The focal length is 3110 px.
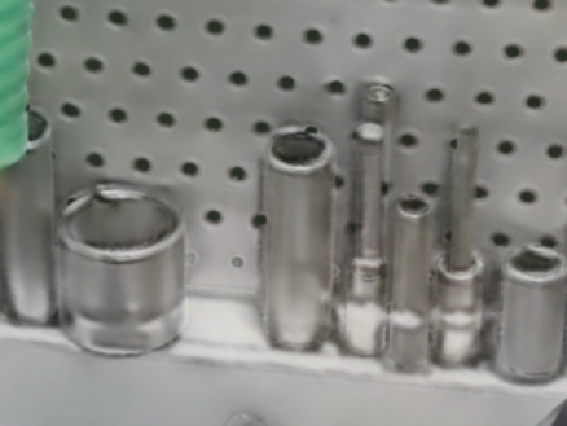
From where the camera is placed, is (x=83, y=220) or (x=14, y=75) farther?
(x=83, y=220)

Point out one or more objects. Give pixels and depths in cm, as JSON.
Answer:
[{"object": "large steel socket", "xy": [140, 277], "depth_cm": 97.2}]

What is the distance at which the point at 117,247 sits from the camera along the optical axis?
39.66 inches

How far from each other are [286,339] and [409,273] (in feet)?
0.17

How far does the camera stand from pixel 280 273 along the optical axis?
38.61 inches

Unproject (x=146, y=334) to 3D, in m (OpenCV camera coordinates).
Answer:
(-0.043, 0.038, 0.985)

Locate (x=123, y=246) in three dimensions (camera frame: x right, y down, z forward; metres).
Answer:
(-0.052, 0.011, 1.007)

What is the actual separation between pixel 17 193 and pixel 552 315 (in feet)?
0.56

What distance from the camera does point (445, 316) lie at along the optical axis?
3.210 feet

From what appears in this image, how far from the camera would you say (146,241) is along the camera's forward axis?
3.293ft

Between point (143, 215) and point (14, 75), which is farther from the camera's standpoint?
point (143, 215)

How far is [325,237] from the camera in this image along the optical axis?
975 mm

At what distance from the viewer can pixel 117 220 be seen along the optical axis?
1.00 m

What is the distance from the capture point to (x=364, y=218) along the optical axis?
964 mm

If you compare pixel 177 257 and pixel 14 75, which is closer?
pixel 14 75

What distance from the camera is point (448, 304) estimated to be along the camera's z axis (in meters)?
0.97

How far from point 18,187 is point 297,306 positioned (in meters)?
0.10

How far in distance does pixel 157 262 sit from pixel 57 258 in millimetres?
36
